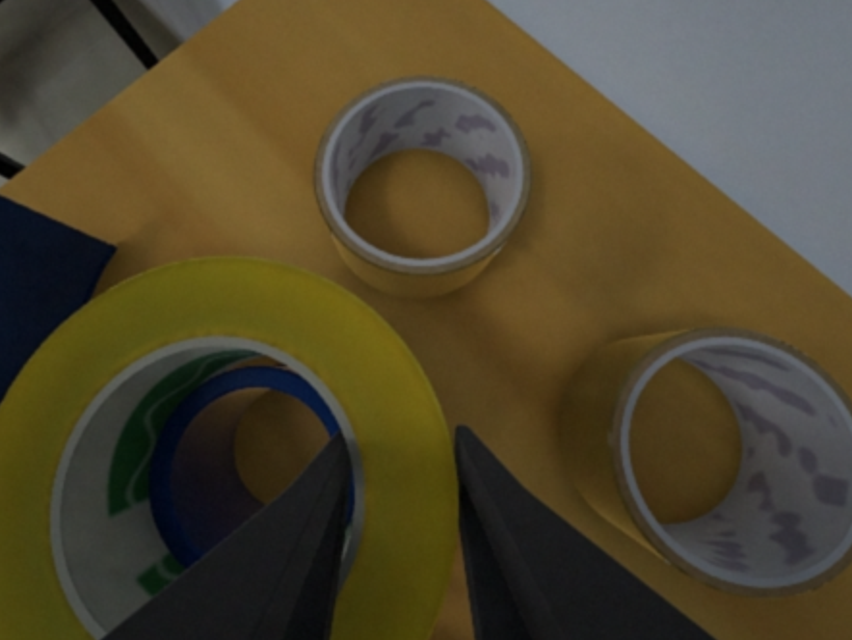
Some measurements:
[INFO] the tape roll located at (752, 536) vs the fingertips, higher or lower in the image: lower
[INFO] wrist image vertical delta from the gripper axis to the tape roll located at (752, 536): 6 cm down
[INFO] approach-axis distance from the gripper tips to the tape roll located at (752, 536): 2 cm
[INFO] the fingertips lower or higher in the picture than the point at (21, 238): lower
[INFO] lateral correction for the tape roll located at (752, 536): right
